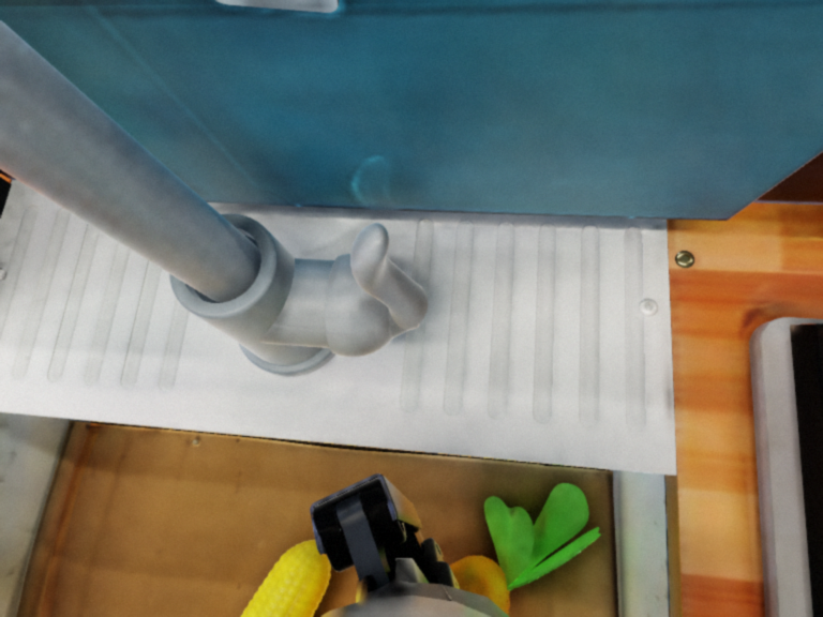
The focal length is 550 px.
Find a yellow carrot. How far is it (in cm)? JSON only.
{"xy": [530, 545], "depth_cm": 27.0}
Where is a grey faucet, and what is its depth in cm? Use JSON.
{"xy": [148, 213], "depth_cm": 12.1}
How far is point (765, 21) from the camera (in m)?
0.099
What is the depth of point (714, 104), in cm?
12.5
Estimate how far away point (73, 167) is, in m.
0.100
